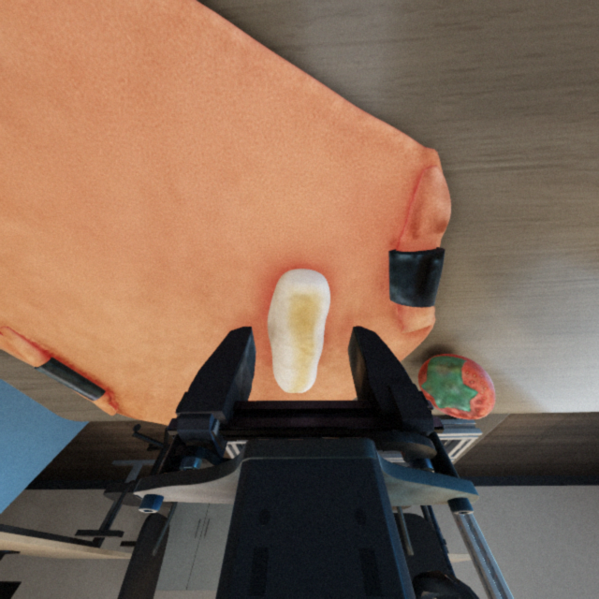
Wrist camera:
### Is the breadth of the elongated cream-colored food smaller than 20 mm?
No.

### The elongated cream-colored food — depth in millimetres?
100 mm.

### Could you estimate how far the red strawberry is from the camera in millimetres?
122 mm.

